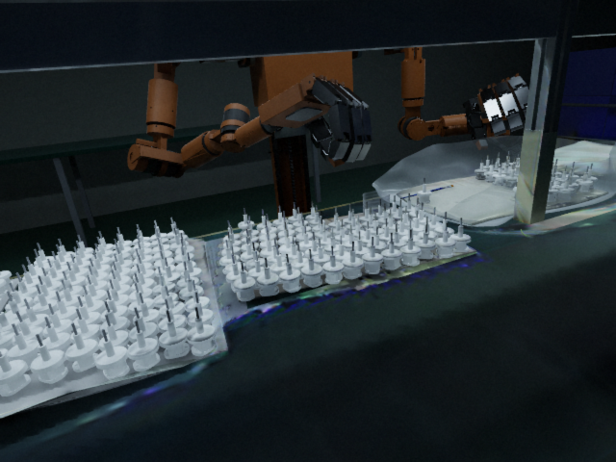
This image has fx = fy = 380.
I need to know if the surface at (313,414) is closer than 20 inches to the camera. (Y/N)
Y

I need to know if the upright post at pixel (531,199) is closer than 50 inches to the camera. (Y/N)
Y

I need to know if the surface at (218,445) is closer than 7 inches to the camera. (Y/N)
N

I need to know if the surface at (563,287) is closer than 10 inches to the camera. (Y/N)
N

